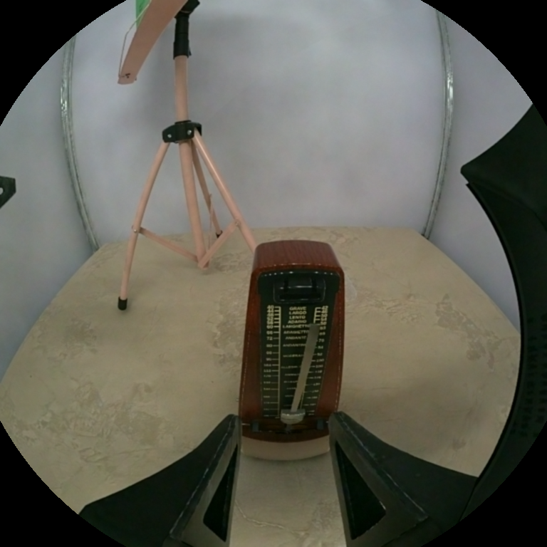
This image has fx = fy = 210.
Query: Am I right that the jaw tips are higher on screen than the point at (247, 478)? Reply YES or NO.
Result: YES
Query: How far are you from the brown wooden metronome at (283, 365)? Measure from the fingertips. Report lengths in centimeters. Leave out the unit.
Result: 3.2
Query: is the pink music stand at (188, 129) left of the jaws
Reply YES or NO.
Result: YES
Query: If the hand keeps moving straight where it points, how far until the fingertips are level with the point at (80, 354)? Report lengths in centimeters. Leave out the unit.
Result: 14.0
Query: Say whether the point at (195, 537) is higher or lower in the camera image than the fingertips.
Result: lower
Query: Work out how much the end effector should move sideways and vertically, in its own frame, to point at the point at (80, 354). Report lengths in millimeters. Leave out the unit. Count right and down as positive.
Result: -329, 90
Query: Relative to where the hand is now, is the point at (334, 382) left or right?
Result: right
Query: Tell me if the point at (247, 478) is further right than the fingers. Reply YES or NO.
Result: NO
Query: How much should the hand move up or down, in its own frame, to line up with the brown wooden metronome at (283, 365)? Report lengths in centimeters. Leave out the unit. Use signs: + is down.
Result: -1.6
